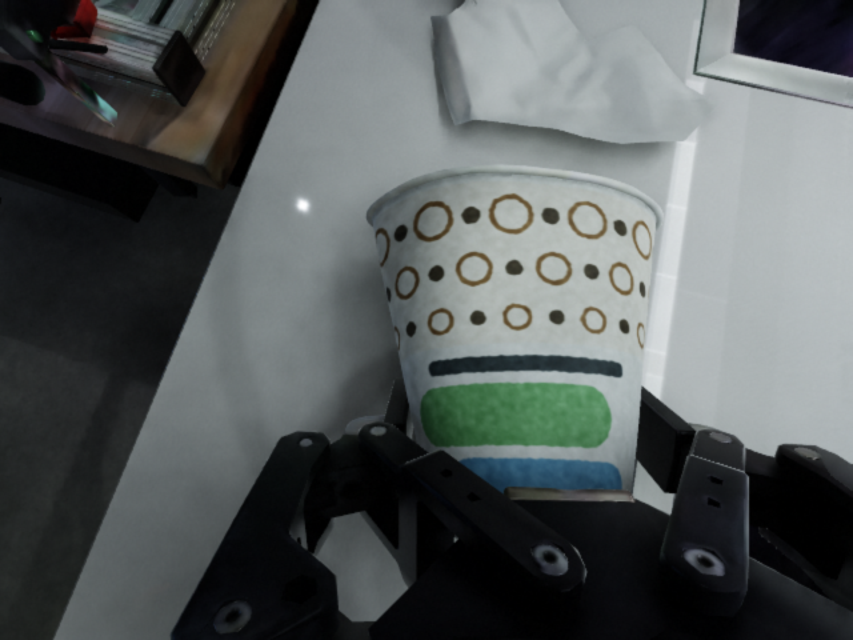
Input: Robot, how far forward along the gripper's axis is pixel (304, 2) from your fingertips?
Output: 11.2 in
Input: does the gripper need to shift right to line up with pixel (260, 190)
Output: no
Input: Give me the fingertip distance to the white crumpled paper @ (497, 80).
Output: 5.8 in
Input: Along the approach direction, how far is pixel (668, 30) past the fingertips?
Output: 3.6 in
Input: In the wrist cam view, is pixel (668, 30) up or down from where the gripper points, and by how much?
Output: 6.5 in up
Input: My fingers vs pixel (668, 30): how far apart, left to right?
Output: 3.6 in right
